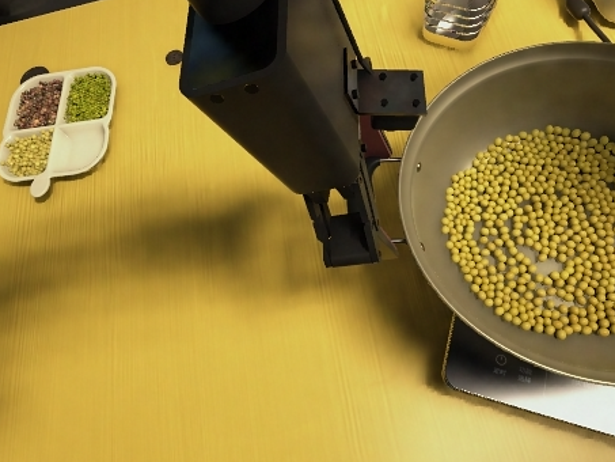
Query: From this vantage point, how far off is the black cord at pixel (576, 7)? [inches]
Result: 21.9 inches
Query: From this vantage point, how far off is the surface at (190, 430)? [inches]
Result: 17.8 inches
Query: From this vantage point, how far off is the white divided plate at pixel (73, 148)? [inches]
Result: 23.8 inches
